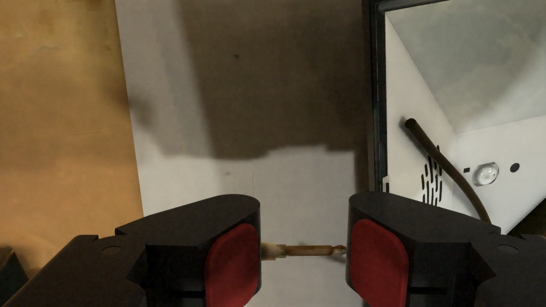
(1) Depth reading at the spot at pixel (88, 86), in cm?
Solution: 24.9cm
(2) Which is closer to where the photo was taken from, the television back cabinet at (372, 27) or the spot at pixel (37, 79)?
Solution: the television back cabinet at (372, 27)
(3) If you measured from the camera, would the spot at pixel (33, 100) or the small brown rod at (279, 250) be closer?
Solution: the small brown rod at (279, 250)
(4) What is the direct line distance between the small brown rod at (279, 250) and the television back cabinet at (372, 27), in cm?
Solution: 10.7cm
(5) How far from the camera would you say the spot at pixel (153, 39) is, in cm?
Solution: 24.3cm
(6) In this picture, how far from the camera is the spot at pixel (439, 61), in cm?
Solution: 20.0cm
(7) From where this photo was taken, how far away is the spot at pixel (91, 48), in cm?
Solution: 24.1cm
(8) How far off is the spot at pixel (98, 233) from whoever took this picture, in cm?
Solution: 29.3cm
